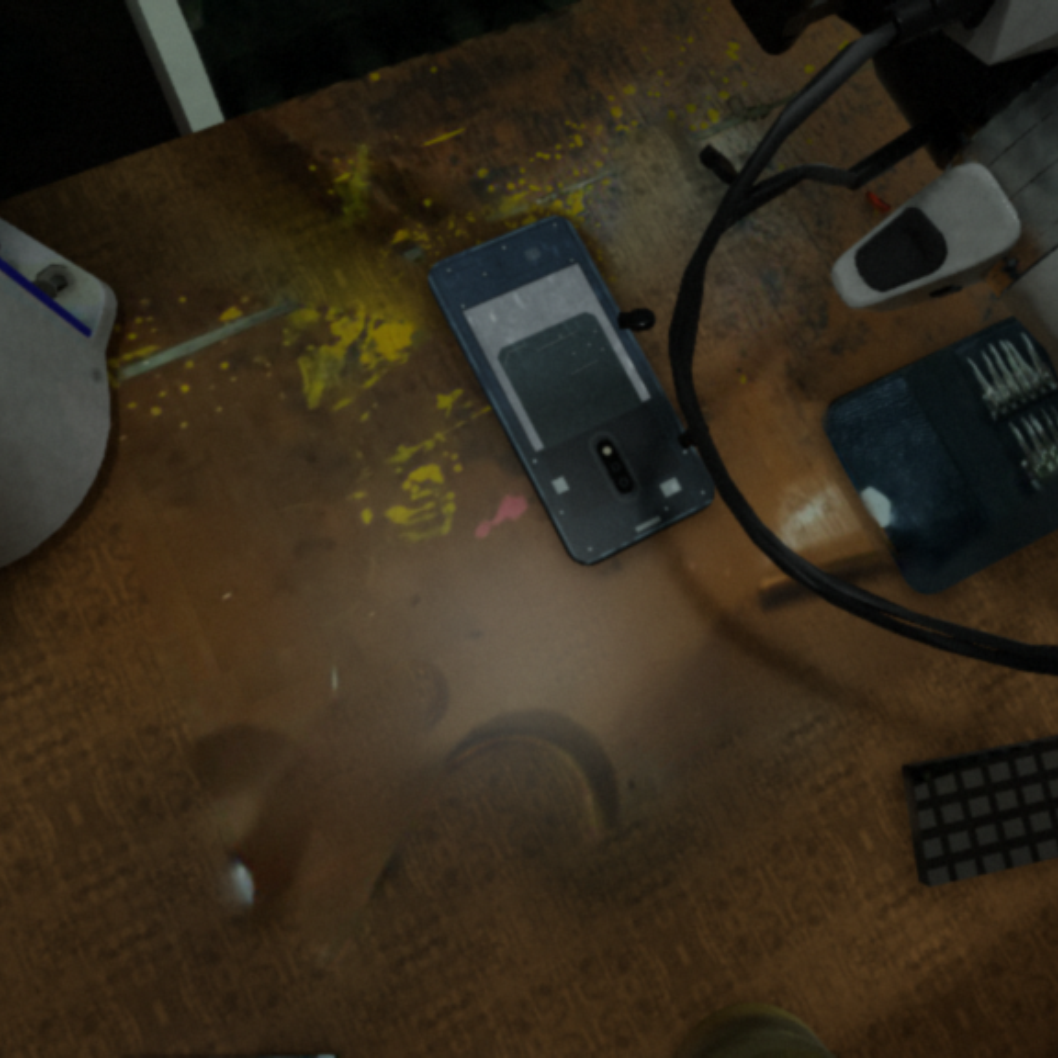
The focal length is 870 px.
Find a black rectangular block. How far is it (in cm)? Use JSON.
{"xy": [998, 825], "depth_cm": 40.8}
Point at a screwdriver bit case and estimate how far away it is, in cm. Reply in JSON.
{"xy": [957, 485], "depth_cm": 44.8}
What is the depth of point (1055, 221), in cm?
27.6
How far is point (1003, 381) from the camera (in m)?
0.463
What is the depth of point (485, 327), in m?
0.428
